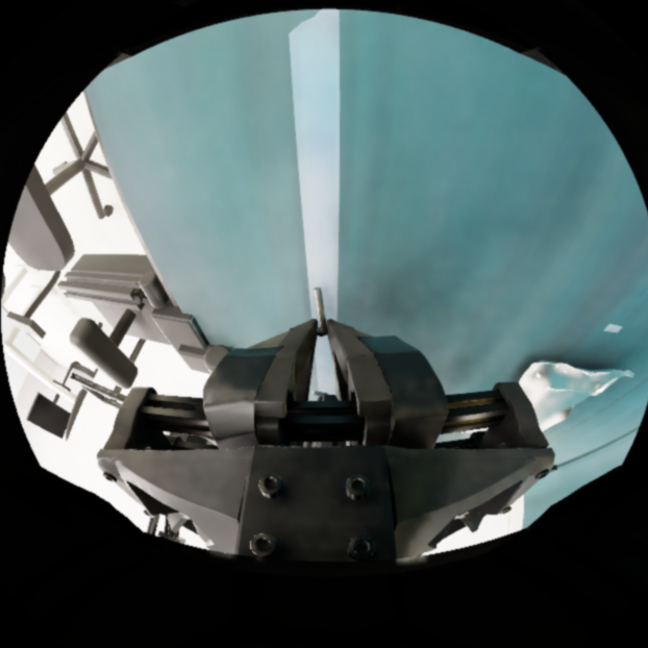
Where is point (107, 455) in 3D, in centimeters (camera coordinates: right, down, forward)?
(-6.9, 4.2, 6.5)

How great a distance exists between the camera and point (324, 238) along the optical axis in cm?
13.2

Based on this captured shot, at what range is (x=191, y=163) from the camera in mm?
107

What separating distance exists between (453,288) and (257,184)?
0.363ft

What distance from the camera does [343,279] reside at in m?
0.152

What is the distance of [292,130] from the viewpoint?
0.092 meters

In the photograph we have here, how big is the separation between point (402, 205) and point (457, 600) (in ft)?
0.407

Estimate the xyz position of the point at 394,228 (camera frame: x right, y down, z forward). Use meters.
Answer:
(0.032, -0.043, 0.120)

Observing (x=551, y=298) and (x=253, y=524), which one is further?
(x=551, y=298)

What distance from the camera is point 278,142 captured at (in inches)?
3.80

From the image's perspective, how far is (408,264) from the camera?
135 millimetres

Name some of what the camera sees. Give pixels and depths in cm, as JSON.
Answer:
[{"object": "silver bag", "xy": [564, 389], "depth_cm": 16.3}]

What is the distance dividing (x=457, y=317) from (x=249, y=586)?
0.535 feet

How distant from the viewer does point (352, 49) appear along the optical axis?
0.206ft

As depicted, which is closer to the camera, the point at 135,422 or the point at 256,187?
the point at 135,422

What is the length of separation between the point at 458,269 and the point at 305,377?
9.3cm

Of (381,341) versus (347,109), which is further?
(381,341)

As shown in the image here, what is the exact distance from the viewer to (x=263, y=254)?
148mm
